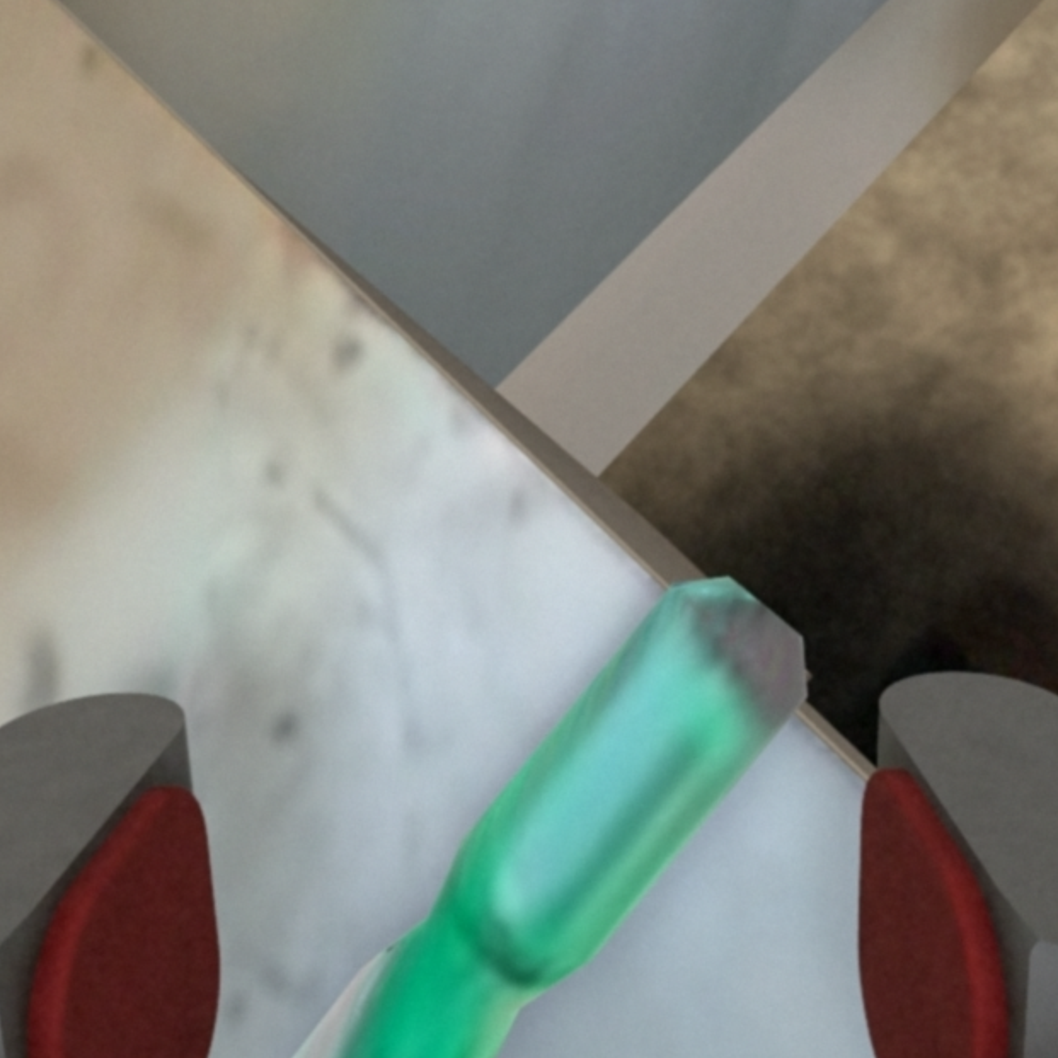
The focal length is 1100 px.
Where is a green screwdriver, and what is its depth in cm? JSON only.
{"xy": [506, 917], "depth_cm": 13.1}
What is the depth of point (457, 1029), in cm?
13.2
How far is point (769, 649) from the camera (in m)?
0.132
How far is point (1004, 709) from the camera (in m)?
0.109
